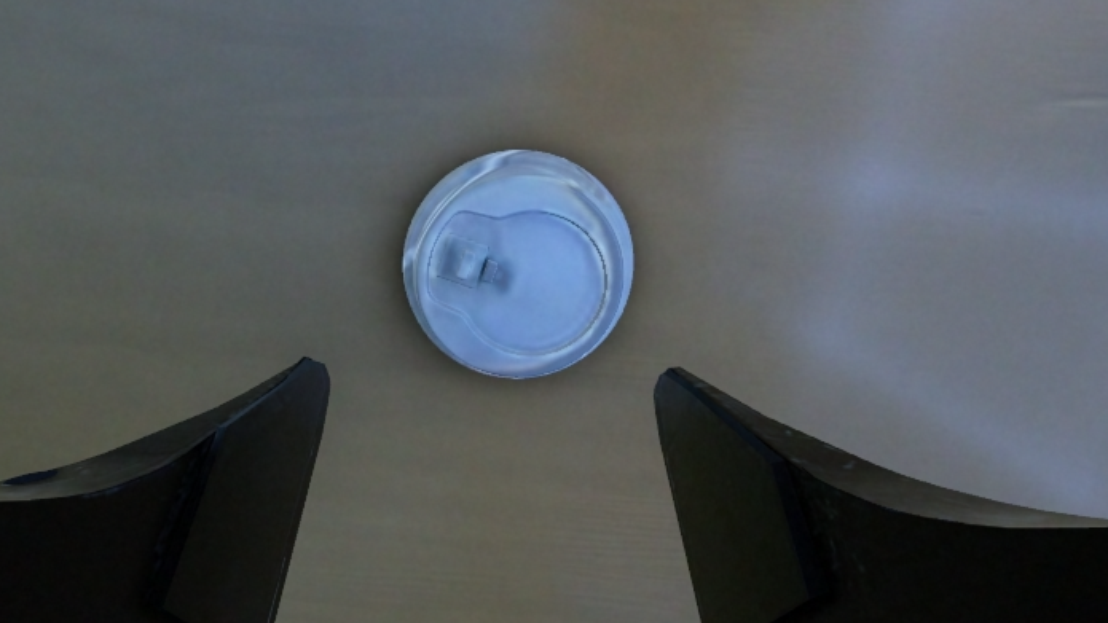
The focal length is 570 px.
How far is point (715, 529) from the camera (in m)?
0.112
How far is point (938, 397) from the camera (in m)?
0.215
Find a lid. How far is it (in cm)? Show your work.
Location: (538, 255)
Opposite edges: (403, 264), (632, 264)
Size in pixels = 632 - 403 = 229 px
True size ≈ 7.8 cm
Depth = focal length * true size / size in pixels = 570 * 7.8 / 229 = 19.4 cm
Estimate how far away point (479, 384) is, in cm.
21.9
